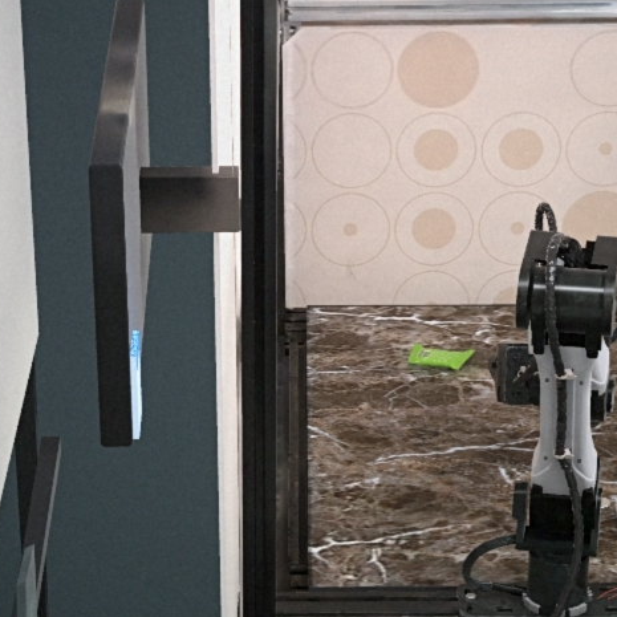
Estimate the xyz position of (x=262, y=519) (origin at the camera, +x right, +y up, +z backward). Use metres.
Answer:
(-0.041, -0.186, -2.010)

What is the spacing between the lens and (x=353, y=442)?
269.3 cm

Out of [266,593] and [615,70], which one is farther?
[615,70]

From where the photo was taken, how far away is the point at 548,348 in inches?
85.10

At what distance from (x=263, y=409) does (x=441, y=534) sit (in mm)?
591

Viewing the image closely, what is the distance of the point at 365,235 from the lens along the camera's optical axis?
304.3 centimetres

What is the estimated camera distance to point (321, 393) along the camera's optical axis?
2808 mm

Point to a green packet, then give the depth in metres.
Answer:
(430,360), 2.866 metres

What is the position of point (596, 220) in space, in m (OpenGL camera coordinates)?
(0.385, 0.117, -3.041)

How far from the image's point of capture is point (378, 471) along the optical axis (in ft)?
8.624

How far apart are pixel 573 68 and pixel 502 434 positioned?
20.96 inches

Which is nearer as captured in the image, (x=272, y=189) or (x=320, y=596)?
(x=272, y=189)

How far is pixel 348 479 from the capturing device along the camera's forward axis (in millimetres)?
2612

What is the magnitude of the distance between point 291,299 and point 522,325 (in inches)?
37.66

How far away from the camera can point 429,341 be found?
2939mm

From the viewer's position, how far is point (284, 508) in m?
2.652

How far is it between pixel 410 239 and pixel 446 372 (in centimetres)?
25.7
